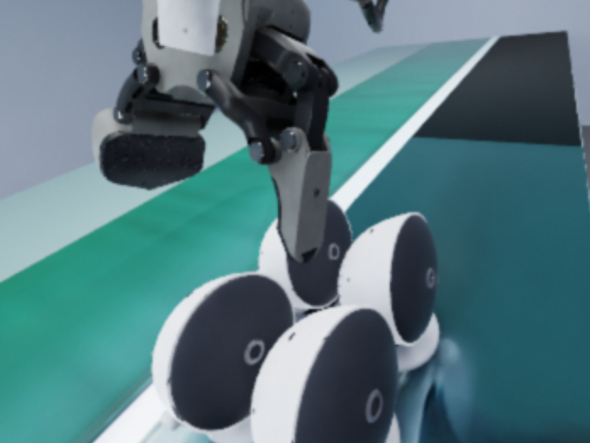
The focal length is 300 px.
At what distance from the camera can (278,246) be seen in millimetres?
280

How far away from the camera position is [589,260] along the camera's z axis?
1.048 feet

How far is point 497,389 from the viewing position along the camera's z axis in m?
0.244

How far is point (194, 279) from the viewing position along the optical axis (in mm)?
473

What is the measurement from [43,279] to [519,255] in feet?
2.366

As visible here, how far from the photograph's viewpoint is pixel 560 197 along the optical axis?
0.422 meters

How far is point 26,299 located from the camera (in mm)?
527

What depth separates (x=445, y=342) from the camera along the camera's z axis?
29.1 centimetres

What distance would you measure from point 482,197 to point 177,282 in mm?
500

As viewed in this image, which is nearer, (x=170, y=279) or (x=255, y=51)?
(x=255, y=51)

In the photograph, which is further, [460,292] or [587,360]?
[460,292]

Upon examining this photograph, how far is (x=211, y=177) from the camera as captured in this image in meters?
0.782

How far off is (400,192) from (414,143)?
0.780 ft

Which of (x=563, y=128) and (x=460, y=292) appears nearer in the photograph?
(x=460, y=292)

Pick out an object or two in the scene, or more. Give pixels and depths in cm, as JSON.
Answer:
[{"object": "white dome", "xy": [341, 425], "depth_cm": 16.1}]

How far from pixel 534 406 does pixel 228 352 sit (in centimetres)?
25.2

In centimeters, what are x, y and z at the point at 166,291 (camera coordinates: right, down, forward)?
(-17.2, 9.8, 46.5)

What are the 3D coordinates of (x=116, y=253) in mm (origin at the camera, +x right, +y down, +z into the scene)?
(-296, 55, 580)
